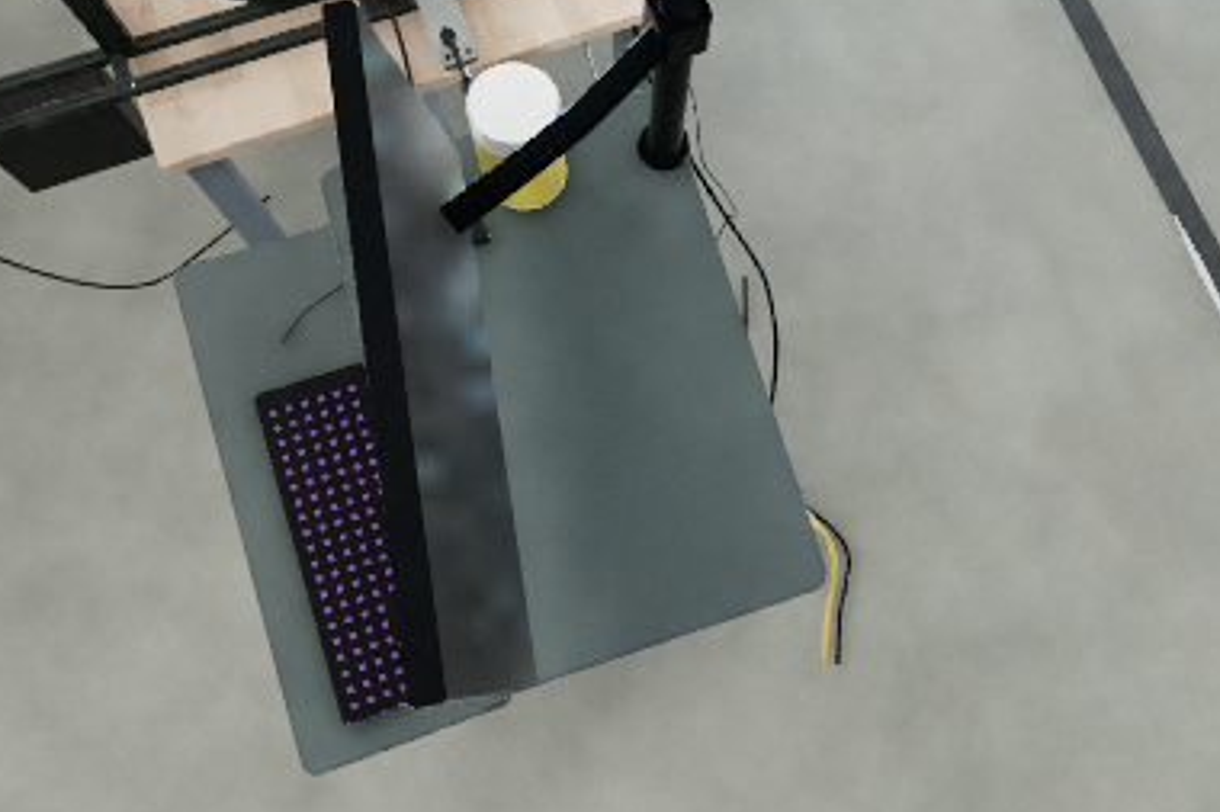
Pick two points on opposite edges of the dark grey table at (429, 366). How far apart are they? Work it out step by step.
Physical size ≈ 69.4 cm
Endpoints: (209, 412), (738, 303)
Size in pixels = √((738 - 209)² + (412 - 303)²) = 540 px
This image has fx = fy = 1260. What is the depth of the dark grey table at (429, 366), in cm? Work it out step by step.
Distance from the camera = focal length × physical size / size in pixels = 1260 × 69.4 / 540 = 161.9 cm
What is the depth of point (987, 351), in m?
2.595
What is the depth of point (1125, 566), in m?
2.507
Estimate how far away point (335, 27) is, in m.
1.090
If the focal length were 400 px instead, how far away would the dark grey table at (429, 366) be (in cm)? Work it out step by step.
Distance from the camera = focal length × physical size / size in pixels = 400 × 69.4 / 540 = 51.4 cm
